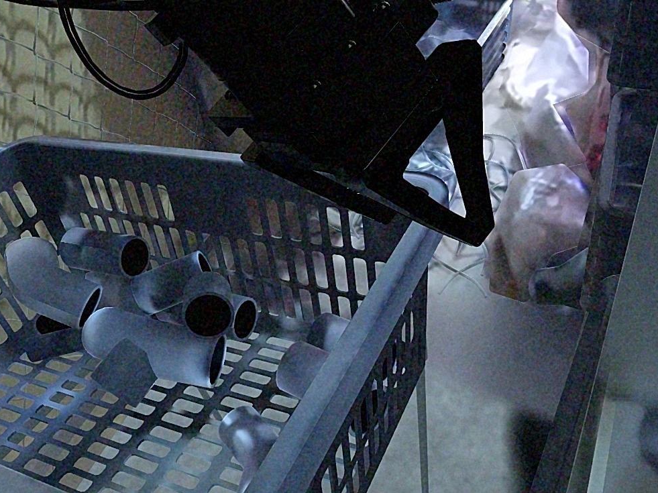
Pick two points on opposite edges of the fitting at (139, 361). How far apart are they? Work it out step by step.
Real span ≈ 12.7 cm
Edges: (84, 348), (218, 380)
Apparent span = √((218 − 84)² + (380 − 348)²) = 138 px
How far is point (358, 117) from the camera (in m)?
0.216
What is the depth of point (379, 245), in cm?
48.2
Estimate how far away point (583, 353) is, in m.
0.593
